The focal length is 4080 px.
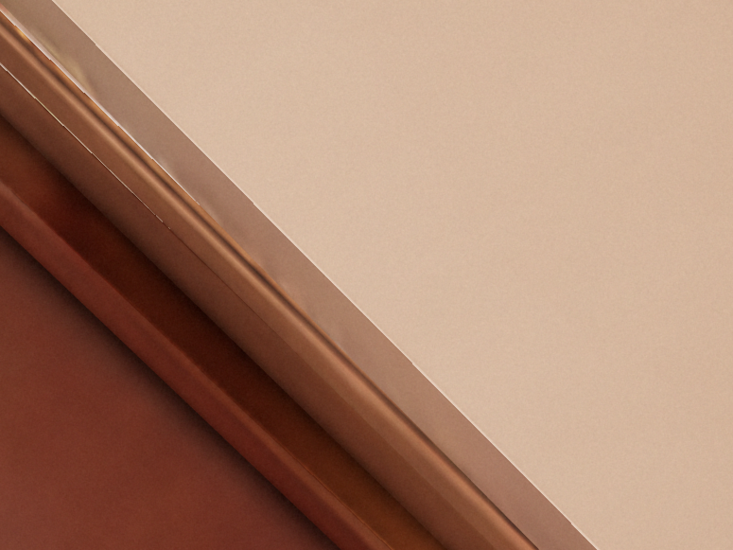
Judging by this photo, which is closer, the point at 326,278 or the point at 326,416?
the point at 326,278

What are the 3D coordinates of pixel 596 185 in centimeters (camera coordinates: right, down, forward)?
(2.7, -1.1, 48.8)

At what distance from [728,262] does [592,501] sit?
0.035 m

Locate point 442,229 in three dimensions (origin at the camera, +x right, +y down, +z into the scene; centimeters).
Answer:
(0.9, -0.5, 48.5)

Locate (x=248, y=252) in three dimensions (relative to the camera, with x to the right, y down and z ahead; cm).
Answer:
(-1.4, -0.3, 49.9)

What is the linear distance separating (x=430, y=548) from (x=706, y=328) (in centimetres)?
5.6

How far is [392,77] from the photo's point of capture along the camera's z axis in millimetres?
495

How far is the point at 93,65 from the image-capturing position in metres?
0.503

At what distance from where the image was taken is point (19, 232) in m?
0.549

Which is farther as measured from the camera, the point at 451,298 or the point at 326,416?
the point at 326,416

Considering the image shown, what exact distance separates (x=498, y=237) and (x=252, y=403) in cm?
5.5

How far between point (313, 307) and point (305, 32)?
3.4cm

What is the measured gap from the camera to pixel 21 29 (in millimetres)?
516

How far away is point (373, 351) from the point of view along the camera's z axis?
48.5cm

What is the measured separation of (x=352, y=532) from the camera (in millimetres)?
522

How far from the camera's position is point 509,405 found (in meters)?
0.474

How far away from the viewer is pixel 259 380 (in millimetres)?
526

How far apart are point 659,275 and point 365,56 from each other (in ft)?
0.151

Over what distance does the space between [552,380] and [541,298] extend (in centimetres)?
1.1

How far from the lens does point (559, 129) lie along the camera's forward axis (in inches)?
19.34
